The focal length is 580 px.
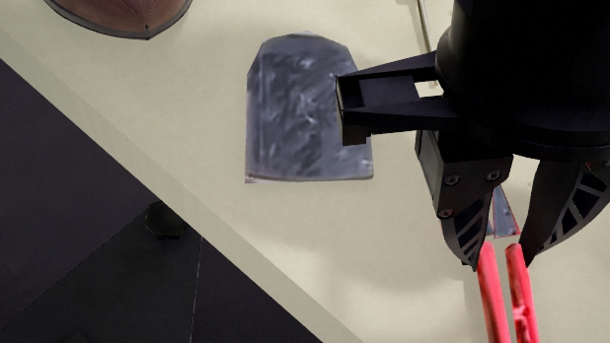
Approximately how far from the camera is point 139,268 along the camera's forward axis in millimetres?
849

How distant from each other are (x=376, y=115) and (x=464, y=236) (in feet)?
0.293

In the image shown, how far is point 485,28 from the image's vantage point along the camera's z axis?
6.67 inches

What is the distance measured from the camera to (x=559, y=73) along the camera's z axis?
0.534 ft

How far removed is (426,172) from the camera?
23.3 cm

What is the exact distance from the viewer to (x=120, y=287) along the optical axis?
32.81 inches

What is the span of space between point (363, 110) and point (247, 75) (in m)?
0.133

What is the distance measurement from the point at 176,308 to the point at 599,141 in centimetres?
74.2

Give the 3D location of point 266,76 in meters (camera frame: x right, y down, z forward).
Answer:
(-0.021, -0.052, 0.313)

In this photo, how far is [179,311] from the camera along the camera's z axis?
0.830m

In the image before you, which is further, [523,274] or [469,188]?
[523,274]

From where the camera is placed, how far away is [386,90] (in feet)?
0.664

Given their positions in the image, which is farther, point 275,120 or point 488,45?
point 275,120

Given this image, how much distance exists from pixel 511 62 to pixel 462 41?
0.020 m

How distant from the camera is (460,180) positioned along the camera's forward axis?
0.686ft

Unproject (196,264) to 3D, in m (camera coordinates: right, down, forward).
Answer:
(-0.162, 0.140, 0.864)

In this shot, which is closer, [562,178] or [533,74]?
[533,74]
